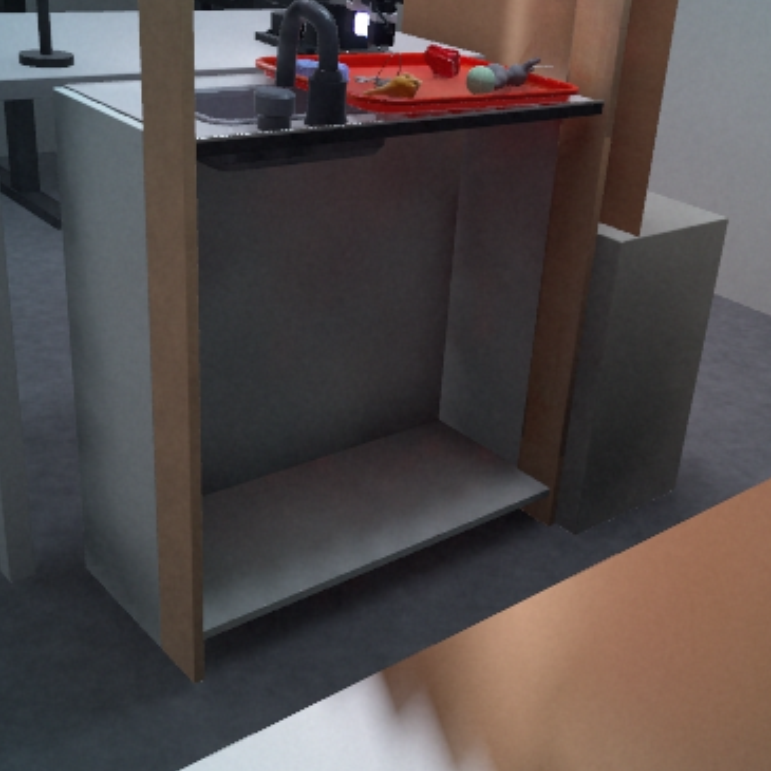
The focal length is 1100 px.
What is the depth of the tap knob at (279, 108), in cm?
125.7
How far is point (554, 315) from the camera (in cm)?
181.8
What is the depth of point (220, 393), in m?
1.747
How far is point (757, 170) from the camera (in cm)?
295.1
